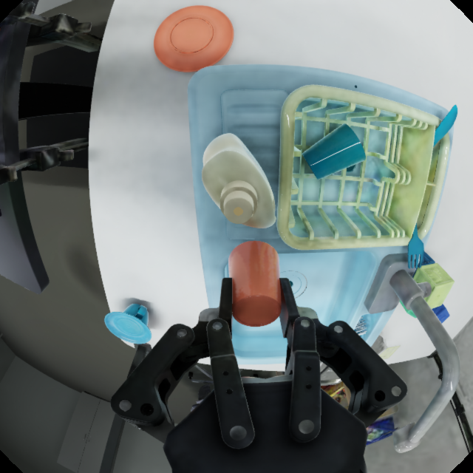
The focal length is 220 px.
Figure out whether the grey toy faucet located at <389, 287> lies left or right of the hand.
=> My answer: right.
Along the gripper's forward direction, how far do the fingertips have left to the grey toy faucet located at <389, 287> (mm)?
=> That'd be 38 millimeters.
how far left-right is the orange plate located at <178, 49> relative to the hand
[mm]
=> Maybe 80 millimeters to the left.
What's the left-right, up-down, front-back correction to get the jaws on the yellow green dish basket located at <411, 189> (mm)?
=> Estimate: 172 millimeters to the right, 63 millimeters up and 63 millimeters forward.
